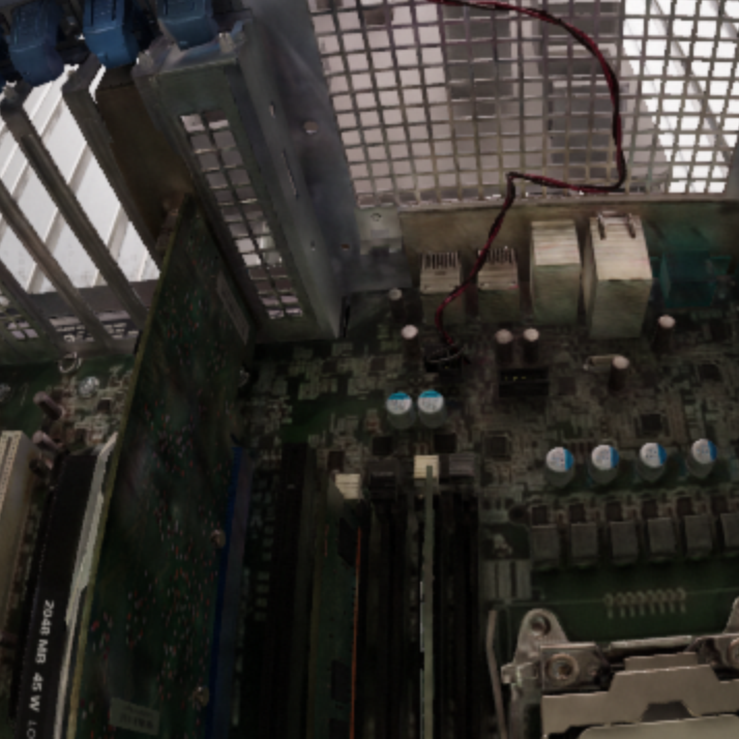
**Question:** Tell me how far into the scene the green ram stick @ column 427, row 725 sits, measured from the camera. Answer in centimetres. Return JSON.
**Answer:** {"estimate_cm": 14}

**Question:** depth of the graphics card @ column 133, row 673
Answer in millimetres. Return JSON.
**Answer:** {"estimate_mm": 137}

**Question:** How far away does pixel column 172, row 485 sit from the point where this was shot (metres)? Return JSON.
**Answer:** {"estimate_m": 0.17}

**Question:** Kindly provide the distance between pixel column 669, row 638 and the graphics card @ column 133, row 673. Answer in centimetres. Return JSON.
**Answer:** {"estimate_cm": 13}

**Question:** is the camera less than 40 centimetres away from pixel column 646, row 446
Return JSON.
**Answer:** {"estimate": true}

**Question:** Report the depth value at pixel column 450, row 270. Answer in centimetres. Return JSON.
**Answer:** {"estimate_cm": 22}

